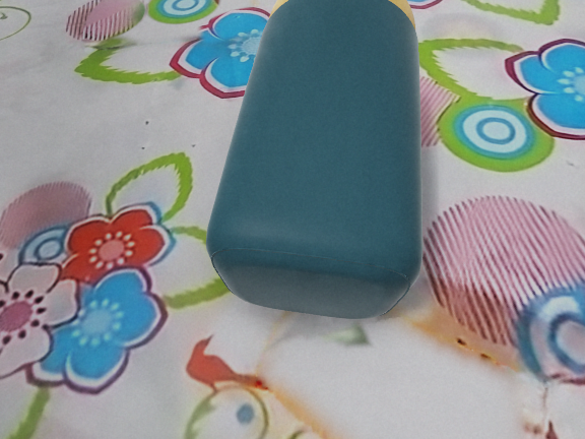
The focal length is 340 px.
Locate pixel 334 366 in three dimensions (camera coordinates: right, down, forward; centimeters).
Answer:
(1.4, 4.9, 11.1)

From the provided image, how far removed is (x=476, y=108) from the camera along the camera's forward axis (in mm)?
171

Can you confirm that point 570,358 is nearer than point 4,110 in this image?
Yes

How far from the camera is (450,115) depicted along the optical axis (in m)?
0.169

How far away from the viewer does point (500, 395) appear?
0.105 metres

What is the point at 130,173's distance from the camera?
6.18 inches

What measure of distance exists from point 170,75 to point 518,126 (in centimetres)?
18.7

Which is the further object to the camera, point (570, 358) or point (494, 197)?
point (494, 197)

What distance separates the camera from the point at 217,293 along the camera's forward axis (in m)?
0.126

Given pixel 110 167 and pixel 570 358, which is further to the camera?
pixel 110 167

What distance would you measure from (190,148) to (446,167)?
12.1 centimetres

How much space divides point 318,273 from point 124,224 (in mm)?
102

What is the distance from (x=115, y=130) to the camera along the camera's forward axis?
0.172m

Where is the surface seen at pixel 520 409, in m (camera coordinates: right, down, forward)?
(0.070, 0.058, 0.103)

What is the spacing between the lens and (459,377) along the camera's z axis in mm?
108

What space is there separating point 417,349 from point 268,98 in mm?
94

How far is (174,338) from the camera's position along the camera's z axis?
0.118 meters

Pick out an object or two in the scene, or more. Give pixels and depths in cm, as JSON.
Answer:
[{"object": "dark teal cup", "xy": [282, 216], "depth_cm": 7.5}]
